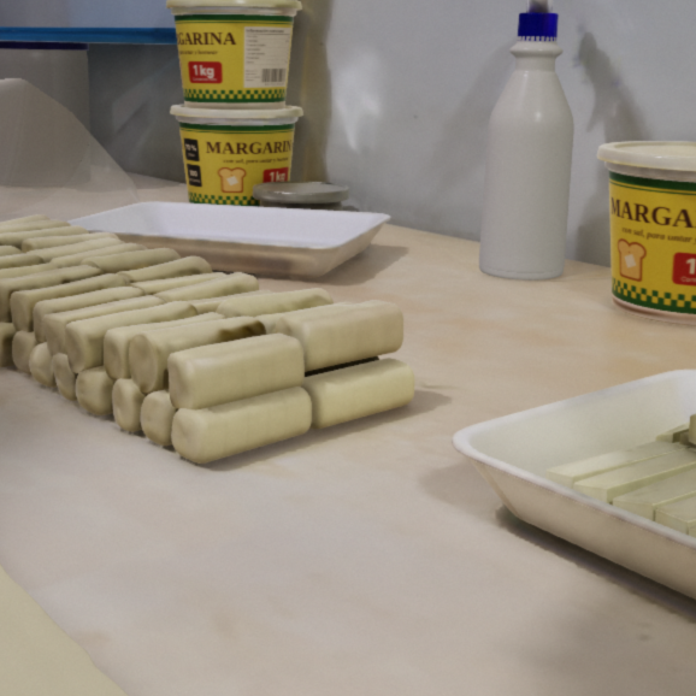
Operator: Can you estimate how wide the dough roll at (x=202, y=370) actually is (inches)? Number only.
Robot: 1.1
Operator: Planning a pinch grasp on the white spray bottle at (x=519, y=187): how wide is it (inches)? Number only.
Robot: 2.6
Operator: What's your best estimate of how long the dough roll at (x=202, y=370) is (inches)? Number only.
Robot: 2.5
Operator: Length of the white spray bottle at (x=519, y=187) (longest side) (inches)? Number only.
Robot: 7.1
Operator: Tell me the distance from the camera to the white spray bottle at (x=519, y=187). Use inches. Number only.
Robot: 31.6
